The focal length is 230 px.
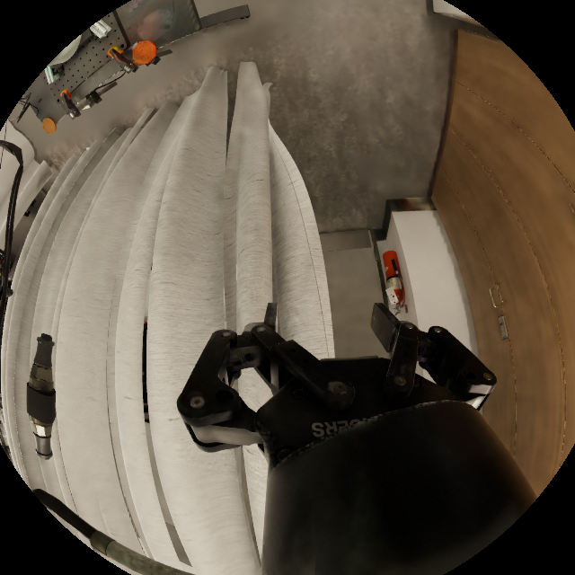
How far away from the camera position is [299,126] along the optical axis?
117.0cm

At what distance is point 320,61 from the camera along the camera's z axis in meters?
0.76

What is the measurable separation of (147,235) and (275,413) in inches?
15.33

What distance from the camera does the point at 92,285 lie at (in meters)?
0.46

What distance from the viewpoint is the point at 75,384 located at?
0.34m

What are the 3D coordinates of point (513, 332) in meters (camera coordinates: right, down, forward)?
(1.058, 0.212, 0.659)

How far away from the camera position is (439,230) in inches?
57.73

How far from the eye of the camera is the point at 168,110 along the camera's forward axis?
0.88 metres

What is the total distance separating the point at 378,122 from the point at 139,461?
1750 millimetres

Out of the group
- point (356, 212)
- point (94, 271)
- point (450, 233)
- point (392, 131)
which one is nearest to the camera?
point (94, 271)

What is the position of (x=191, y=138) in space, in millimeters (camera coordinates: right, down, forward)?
(-225, -350, 417)

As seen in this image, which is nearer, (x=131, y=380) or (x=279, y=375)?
(x=279, y=375)

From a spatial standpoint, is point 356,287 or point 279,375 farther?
point 356,287

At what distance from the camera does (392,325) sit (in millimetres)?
131

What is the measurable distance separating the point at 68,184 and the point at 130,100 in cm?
67.0

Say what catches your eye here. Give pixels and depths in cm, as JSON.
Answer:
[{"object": "fire extinguisher", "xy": [394, 292], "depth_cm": 151.5}]

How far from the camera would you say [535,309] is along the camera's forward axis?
0.52m

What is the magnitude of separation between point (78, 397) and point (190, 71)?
1553 millimetres
